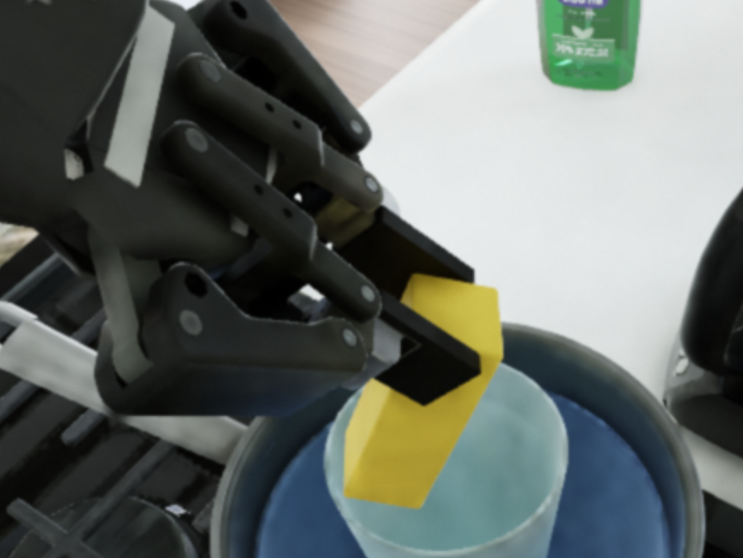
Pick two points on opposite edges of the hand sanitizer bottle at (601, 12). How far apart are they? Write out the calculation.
Physical span ≈ 7.3 cm
Edge pixels: (536, 12), (643, 12)
Apparent span = 643 - 536 = 107 px
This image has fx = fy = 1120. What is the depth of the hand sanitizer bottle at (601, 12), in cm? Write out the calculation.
Distance from the camera = focal length * physical span / apparent span = 1120 * 7.3 / 107 = 76.4 cm
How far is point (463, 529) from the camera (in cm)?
50.6
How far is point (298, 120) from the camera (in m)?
0.284
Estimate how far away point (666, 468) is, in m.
0.455
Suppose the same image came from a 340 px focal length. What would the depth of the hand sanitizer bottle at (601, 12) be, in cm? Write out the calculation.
Distance from the camera = focal length * physical span / apparent span = 340 * 7.3 / 107 = 23.2 cm
